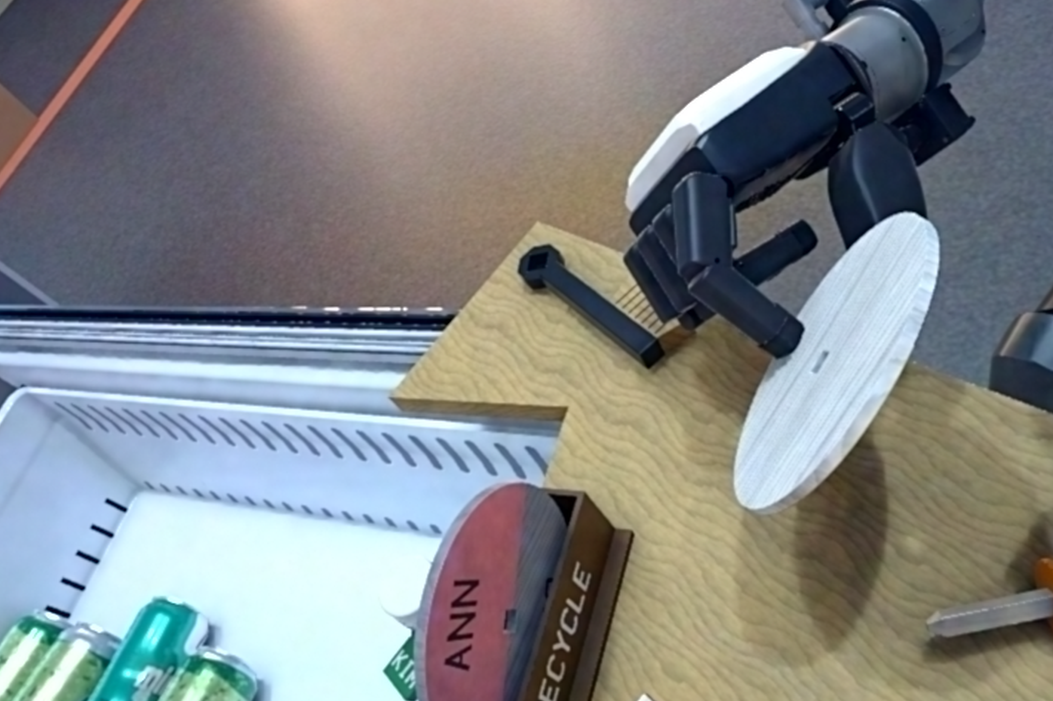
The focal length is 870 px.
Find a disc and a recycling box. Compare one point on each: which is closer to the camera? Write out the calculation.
Disc: at (866, 335), depth ≈ 28.9 cm
Recycling box: at (589, 562), depth ≈ 41.2 cm
Compare the depths: 28.9 < 41.2
Answer: disc
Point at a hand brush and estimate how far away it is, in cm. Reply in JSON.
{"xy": [639, 325], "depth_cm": 48.4}
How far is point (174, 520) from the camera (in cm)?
92.6
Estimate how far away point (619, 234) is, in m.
1.80
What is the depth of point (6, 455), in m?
0.85
